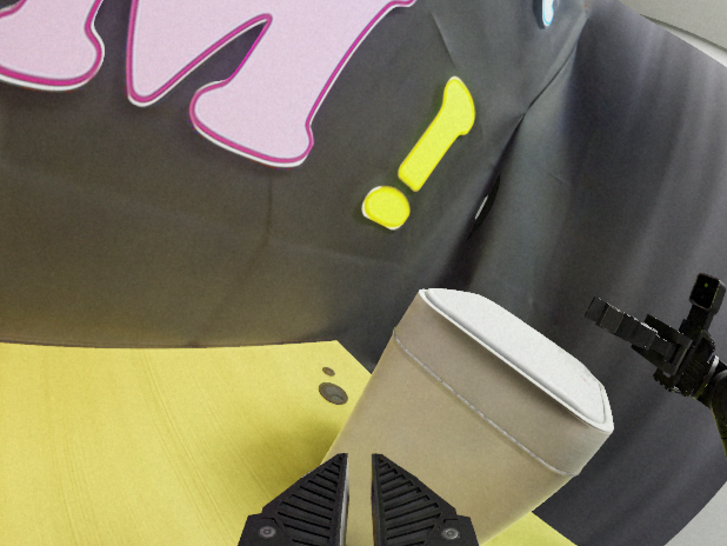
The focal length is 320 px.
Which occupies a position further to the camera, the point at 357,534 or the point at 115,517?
the point at 357,534

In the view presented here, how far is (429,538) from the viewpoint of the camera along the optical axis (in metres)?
0.070

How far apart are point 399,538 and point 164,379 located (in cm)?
43.8

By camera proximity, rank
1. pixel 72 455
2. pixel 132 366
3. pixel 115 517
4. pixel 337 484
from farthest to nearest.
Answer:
pixel 132 366 > pixel 72 455 > pixel 115 517 > pixel 337 484

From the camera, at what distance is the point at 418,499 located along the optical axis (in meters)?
0.089

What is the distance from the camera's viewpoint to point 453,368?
0.232 m

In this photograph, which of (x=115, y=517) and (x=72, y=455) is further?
(x=72, y=455)

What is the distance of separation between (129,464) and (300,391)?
319 mm

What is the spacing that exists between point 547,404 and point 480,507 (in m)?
0.106

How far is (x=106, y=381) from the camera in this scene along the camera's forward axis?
1.038 ft

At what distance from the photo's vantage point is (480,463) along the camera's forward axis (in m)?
0.208

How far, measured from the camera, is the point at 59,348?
11.80 inches

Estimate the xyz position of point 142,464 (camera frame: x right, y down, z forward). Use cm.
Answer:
(-24.2, 21.1, 25.5)

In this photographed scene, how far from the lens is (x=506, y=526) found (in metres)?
0.197

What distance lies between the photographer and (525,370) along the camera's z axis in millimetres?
206

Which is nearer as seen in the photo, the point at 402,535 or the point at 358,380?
the point at 402,535

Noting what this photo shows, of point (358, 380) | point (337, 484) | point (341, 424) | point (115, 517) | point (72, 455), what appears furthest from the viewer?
point (358, 380)

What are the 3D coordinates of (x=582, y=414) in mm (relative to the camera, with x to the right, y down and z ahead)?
(153, 100, 176)

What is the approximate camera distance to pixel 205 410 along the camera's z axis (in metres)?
0.383

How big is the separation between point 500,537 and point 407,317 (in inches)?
17.01

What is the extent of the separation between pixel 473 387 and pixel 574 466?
0.341 ft

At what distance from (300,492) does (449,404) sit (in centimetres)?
16.6

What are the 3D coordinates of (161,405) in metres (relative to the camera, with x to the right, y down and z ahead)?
(-0.265, 0.175, 0.345)
